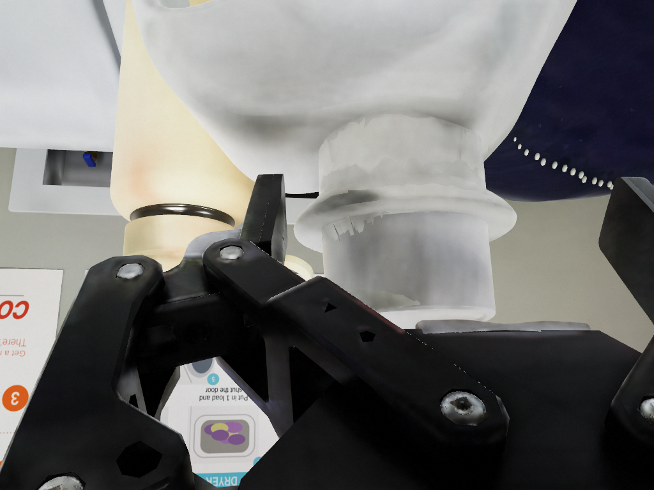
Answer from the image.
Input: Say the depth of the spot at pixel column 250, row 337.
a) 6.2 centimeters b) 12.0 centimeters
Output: b
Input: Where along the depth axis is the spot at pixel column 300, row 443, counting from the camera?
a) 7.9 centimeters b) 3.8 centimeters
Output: a
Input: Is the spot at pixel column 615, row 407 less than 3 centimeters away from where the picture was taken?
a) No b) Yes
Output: a
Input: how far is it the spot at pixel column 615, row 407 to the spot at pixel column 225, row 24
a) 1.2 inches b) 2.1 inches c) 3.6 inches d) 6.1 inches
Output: d
